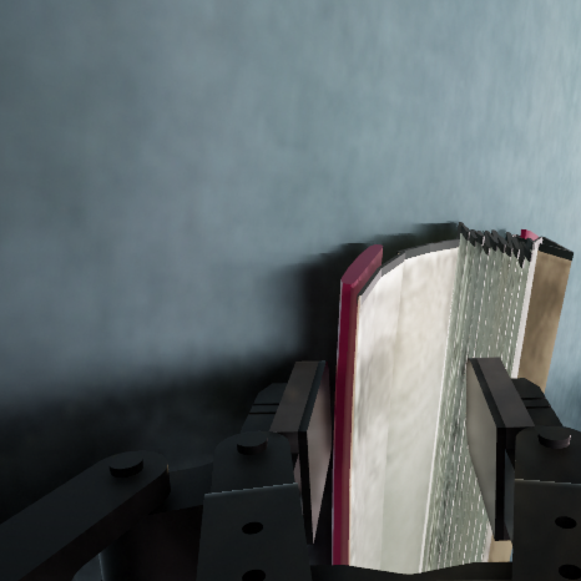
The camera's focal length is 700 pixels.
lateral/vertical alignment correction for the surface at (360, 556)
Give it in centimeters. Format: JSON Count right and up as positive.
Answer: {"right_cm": -0.9, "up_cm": -4.6}
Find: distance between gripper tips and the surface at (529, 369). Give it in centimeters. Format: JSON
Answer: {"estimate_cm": 6.2}
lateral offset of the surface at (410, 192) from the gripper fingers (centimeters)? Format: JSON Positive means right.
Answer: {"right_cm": 0.4}
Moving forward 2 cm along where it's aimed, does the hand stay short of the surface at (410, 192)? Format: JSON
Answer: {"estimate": true}
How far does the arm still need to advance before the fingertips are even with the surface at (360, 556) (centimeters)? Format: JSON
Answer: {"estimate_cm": 1.4}
